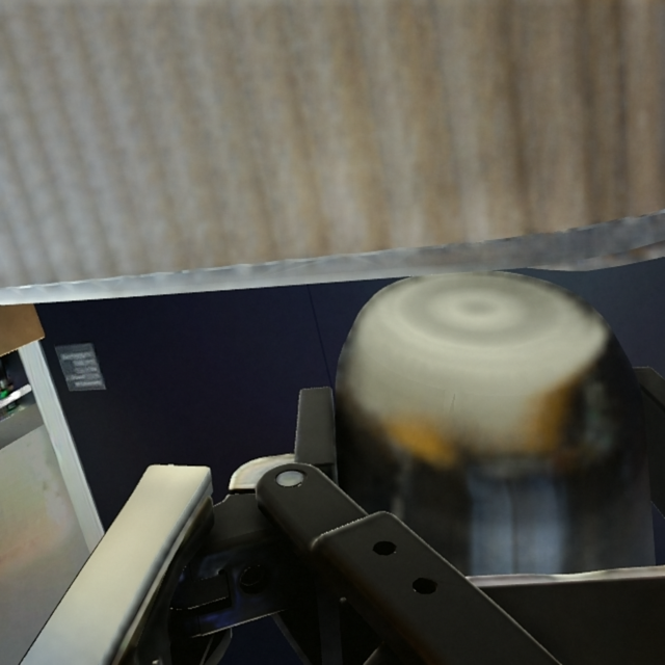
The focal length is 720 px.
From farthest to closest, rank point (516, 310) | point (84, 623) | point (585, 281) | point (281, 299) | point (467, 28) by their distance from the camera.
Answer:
point (281, 299) > point (585, 281) > point (516, 310) > point (84, 623) > point (467, 28)

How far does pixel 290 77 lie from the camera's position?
0.199ft

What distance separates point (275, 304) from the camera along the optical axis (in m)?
2.140

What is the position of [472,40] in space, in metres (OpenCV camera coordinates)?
(0.010, -0.020, 0.051)

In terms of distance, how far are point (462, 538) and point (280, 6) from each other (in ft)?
0.307

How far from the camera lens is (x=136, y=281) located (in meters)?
0.085

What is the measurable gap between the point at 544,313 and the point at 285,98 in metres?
0.097

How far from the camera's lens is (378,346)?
14.1cm

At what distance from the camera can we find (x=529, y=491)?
119 mm

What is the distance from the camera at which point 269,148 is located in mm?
65

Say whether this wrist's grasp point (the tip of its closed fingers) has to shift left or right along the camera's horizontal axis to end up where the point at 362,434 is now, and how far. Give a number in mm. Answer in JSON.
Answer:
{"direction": "left", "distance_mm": 27}

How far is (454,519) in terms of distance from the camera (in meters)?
0.124

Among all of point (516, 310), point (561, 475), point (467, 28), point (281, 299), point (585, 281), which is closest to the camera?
point (467, 28)

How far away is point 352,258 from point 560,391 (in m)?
0.070

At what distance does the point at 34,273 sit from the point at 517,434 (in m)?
0.078

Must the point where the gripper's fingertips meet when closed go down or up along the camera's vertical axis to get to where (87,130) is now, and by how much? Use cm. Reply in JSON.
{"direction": "up", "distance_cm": 3.9}

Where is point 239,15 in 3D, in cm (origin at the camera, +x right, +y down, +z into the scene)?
(-0.8, -2.7, 6.1)

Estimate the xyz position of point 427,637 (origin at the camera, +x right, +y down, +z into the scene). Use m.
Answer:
(0.010, 0.033, 0.079)

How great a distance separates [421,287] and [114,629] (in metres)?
0.104

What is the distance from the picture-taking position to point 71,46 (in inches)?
2.92

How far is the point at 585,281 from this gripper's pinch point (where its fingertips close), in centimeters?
172.3

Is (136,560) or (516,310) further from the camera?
(516,310)

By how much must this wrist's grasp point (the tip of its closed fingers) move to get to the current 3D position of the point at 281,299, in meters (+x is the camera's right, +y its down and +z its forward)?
(-0.184, -0.114, 1.955)

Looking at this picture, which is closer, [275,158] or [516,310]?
[275,158]

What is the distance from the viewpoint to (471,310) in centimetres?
15.0

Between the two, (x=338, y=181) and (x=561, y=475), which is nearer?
(x=338, y=181)

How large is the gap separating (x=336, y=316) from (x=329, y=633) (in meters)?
1.978
